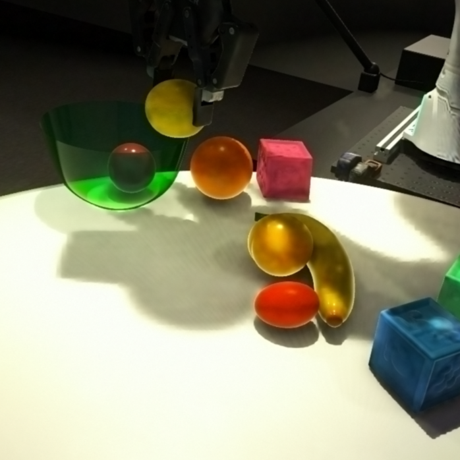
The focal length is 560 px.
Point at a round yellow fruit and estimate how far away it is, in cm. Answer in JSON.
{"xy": [285, 246], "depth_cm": 50.1}
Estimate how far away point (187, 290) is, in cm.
49.6
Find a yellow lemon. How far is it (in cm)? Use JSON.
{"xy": [163, 114], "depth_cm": 51.8}
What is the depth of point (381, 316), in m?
0.42
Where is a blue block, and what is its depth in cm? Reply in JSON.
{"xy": [426, 335], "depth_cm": 40.3}
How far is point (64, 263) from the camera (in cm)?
50.5
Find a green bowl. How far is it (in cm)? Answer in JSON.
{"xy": [84, 134], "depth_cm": 64.0}
